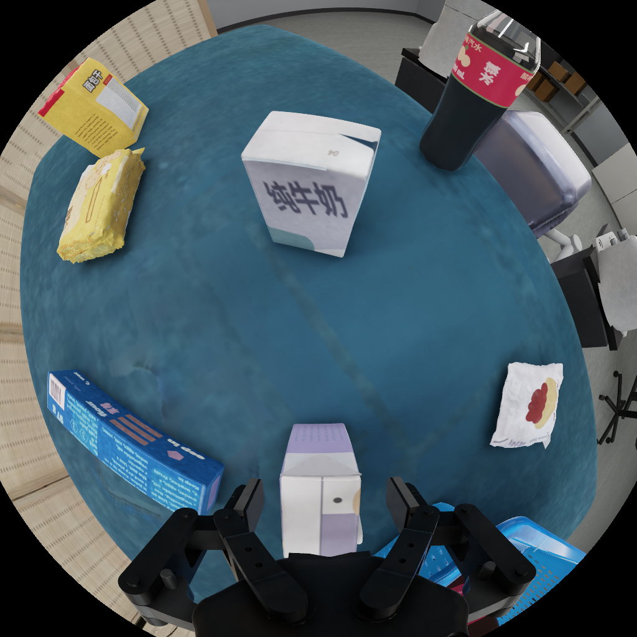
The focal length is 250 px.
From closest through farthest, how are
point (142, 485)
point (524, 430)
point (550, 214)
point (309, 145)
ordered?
1. point (309, 145)
2. point (142, 485)
3. point (524, 430)
4. point (550, 214)

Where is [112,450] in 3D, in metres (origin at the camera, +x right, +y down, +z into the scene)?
(-0.176, 0.113, 0.137)

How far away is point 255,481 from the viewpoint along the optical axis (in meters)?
0.12

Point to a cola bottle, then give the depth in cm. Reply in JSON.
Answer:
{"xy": [480, 91], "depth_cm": 10.4}

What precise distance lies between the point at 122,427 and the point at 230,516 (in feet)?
0.49

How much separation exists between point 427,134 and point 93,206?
1.149 feet

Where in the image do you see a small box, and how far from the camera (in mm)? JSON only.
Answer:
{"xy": [313, 514], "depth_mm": 97}

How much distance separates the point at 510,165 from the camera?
284mm

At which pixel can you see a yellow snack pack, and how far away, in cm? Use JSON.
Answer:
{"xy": [97, 204], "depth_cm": 15.6}

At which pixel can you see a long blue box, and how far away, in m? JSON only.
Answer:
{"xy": [144, 444], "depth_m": 0.148}

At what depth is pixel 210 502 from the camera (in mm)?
157

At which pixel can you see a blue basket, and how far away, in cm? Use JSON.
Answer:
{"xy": [509, 522], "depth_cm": 8.0}

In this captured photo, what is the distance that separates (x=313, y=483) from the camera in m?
0.10

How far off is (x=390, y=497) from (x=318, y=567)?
7.6cm

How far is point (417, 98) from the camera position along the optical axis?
323 mm

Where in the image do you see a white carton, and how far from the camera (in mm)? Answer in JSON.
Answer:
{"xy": [311, 173], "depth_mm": 103}

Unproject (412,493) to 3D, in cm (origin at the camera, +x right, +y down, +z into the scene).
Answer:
(5.2, 9.7, 10.6)

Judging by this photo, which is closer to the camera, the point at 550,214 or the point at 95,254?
the point at 95,254

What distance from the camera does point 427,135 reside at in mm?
189

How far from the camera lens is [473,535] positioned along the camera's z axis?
5.6 cm

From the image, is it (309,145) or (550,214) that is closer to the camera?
(309,145)

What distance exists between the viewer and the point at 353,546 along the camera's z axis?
9.4 cm

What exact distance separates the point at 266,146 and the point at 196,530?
18.2cm
